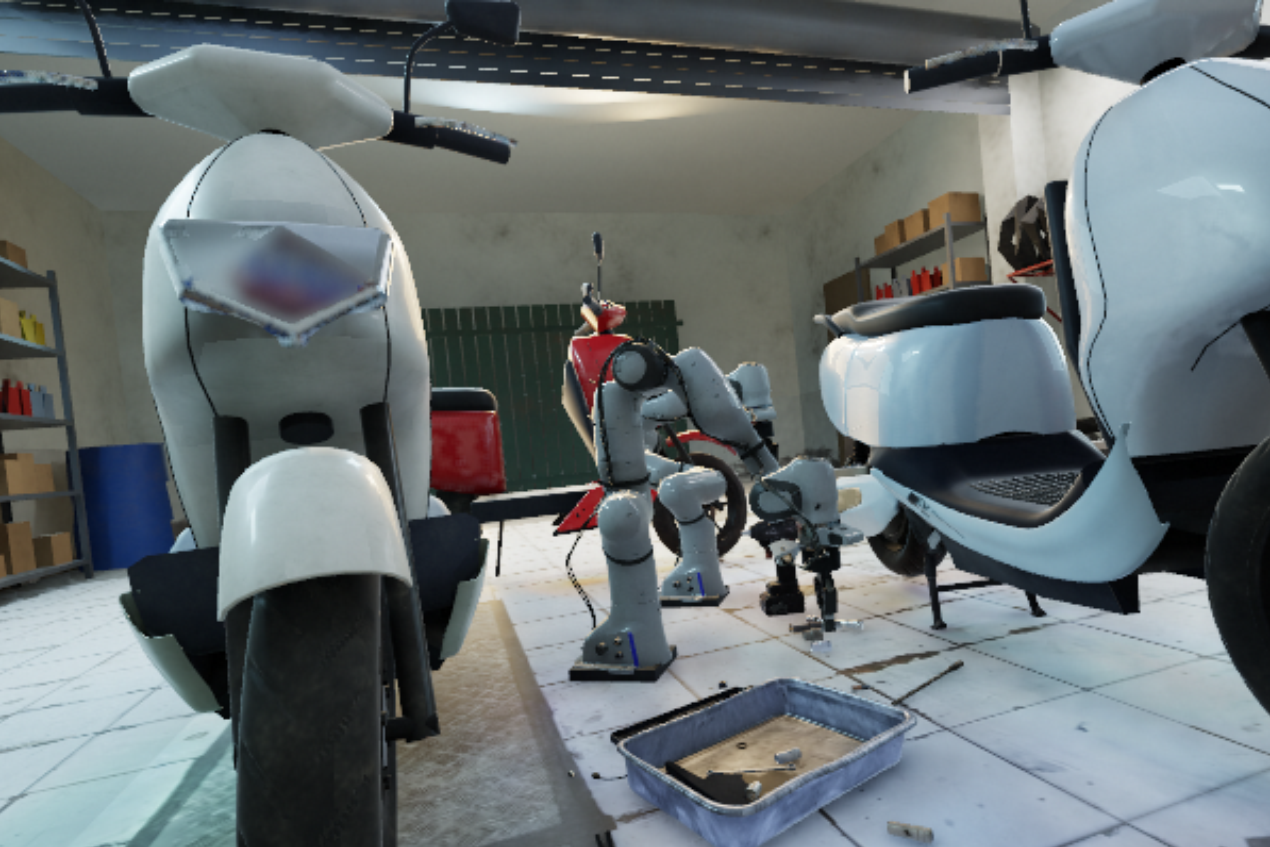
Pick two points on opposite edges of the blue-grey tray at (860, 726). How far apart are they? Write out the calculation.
Actual span ≈ 40.0 cm
Edge pixels: (657, 807), (901, 708)
Span in the image = √((901 − 657)² + (807 − 708)²) = 263 px
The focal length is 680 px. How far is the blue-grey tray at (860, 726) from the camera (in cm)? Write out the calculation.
Depth = focal length × actual span ÷ span in the image = 680 × 40.0 ÷ 263 = 103.4 cm
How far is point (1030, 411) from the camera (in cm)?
146.3
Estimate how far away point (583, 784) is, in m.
1.039
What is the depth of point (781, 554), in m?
1.329
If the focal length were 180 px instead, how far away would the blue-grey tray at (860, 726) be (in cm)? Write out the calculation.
Depth = focal length × actual span ÷ span in the image = 180 × 40.0 ÷ 263 = 27.4 cm
